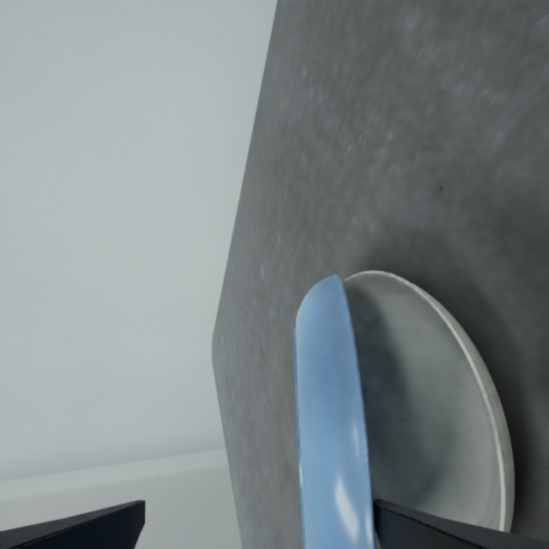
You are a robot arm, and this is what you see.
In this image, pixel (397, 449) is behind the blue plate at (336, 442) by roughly 0.110 m.
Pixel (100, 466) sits 1.209 m from the camera.
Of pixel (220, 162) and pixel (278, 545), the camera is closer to pixel (278, 545).
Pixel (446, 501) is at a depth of 0.222 m.
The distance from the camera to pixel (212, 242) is 0.758 m.
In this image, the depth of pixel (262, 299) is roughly 0.570 m.
